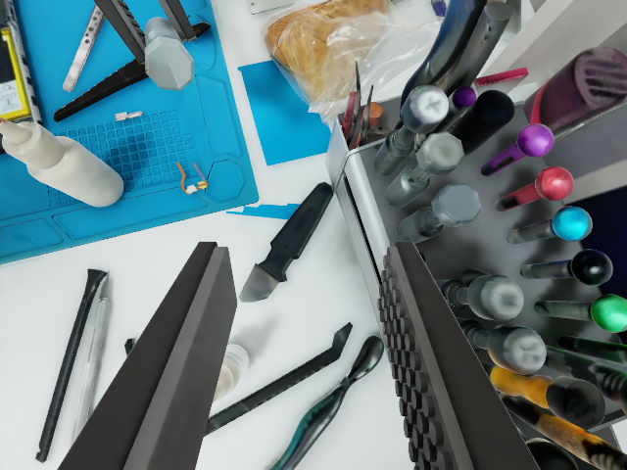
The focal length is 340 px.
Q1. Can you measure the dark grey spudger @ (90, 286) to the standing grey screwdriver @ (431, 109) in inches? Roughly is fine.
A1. Roughly 11 inches

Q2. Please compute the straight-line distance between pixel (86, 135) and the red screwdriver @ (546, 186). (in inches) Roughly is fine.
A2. Roughly 13 inches

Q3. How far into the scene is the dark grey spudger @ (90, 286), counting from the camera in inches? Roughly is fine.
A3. Roughly 11 inches

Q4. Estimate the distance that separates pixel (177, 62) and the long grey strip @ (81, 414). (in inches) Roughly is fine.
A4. Roughly 10 inches

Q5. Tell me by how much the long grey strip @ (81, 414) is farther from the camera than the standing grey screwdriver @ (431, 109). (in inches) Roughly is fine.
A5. Roughly 4 inches

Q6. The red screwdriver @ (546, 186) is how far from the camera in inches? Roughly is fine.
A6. Roughly 6 inches

